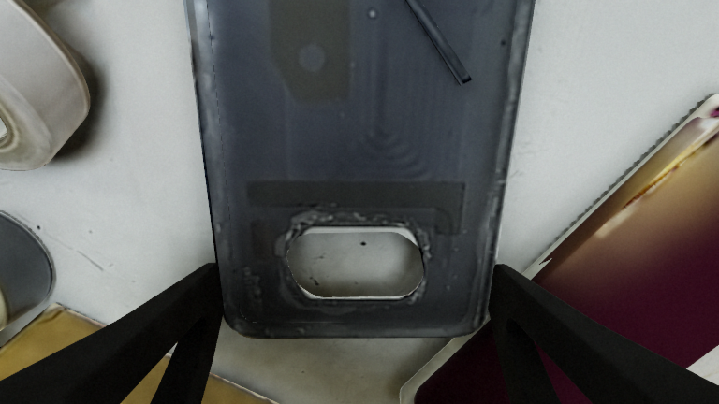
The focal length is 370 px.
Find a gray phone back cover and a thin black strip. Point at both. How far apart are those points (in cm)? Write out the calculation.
Gray phone back cover: pixel (359, 135), depth ≈ 9.5 cm
Thin black strip: pixel (421, 16), depth ≈ 8.5 cm
Offset in the image plane ≈ 2.9 cm
Depth offset = 9.5 - 8.5 = 1.0 cm
Distance = √(offset in the image plane² + depth offset²) = √(2.9² + 1.0²) = 3.1 cm
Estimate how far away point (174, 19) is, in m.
0.104
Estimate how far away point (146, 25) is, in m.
0.104
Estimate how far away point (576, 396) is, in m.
0.141
